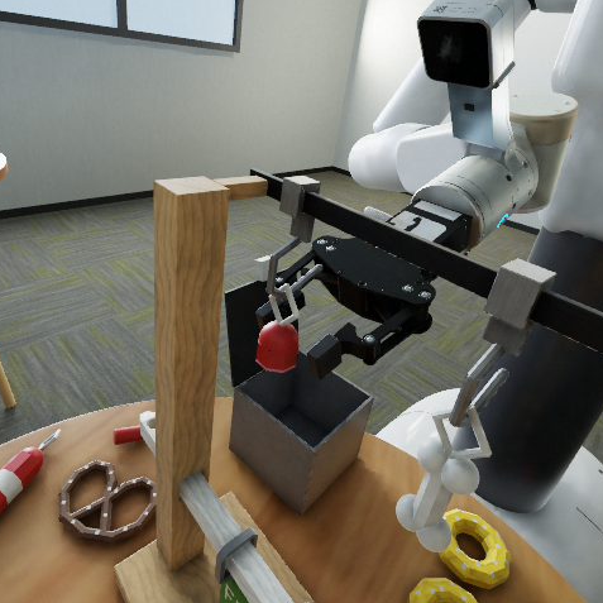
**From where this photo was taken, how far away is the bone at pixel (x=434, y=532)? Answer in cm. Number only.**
18.3

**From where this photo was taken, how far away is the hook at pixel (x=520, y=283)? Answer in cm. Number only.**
12.7

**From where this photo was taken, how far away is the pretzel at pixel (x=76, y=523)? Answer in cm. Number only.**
31.9

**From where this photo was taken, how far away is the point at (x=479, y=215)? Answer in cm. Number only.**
28.3

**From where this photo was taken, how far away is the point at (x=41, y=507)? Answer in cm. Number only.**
33.2

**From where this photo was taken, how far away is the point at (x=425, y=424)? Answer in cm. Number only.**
92.8

